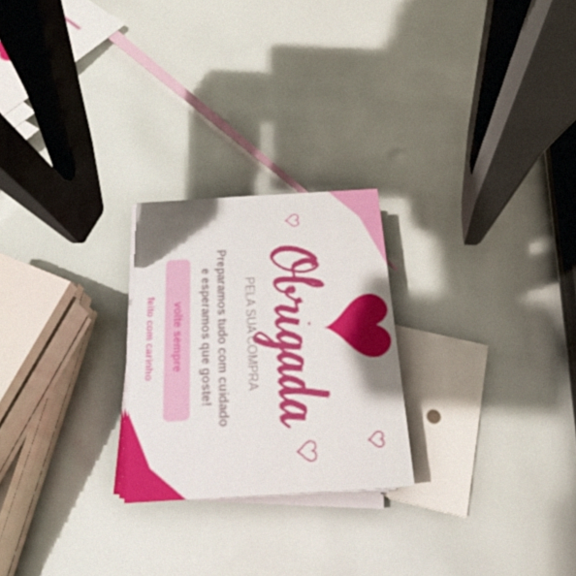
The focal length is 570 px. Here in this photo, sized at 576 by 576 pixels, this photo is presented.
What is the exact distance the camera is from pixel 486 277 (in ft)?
0.583

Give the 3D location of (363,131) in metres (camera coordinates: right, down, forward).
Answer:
(0.026, -0.054, 0.198)

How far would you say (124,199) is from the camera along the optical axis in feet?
0.624

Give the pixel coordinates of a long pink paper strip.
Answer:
(208,113)

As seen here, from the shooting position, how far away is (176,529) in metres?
0.153

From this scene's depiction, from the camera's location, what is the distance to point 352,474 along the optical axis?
0.138 m

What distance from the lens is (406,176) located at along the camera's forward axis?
0.191 meters

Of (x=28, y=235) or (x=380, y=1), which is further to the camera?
(x=380, y=1)

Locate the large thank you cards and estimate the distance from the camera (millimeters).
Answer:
(270, 414), 143 millimeters

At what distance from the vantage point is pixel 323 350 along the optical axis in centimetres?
14.9

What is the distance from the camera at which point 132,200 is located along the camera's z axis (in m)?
0.190

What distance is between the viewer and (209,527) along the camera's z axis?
0.154 m

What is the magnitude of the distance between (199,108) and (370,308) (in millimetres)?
98

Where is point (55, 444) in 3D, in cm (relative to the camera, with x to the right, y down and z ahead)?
(-6.6, 4.5, 16.2)

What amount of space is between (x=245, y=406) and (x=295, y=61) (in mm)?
131

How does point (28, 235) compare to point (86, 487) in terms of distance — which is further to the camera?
point (28, 235)

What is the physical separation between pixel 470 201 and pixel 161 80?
0.133m

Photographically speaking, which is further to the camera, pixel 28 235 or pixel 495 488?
pixel 28 235
